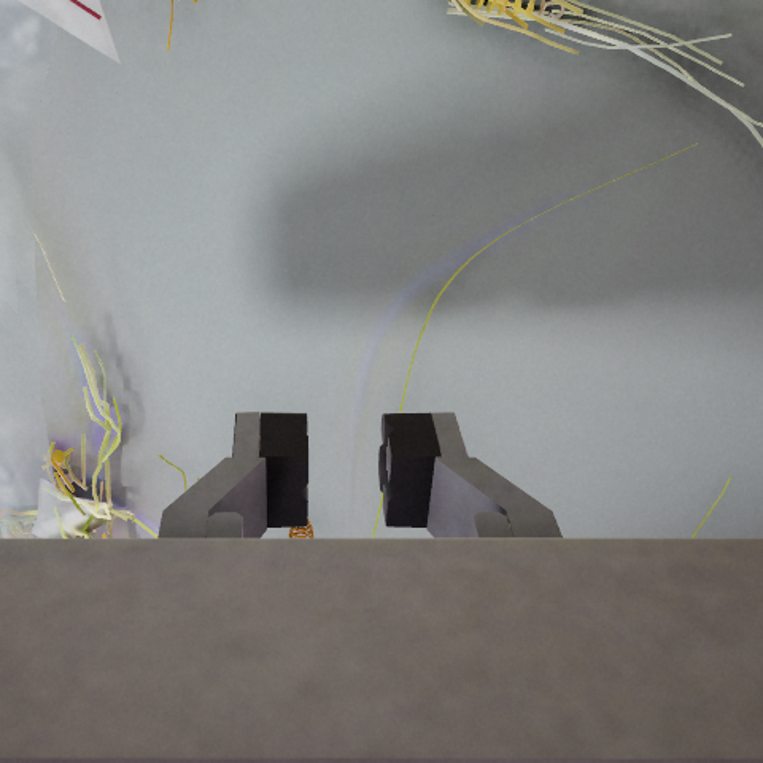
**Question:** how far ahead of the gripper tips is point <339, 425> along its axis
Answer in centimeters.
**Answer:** 4.9 centimeters

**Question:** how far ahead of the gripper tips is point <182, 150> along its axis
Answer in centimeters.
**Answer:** 4.8 centimeters

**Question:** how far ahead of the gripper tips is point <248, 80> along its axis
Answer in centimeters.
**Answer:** 4.8 centimeters

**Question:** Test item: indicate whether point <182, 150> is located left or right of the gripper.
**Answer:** Left

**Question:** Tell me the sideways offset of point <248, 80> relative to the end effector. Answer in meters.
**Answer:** Left 0.020 meters

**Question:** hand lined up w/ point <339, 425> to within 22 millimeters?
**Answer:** No

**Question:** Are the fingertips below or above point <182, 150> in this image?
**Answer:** Below

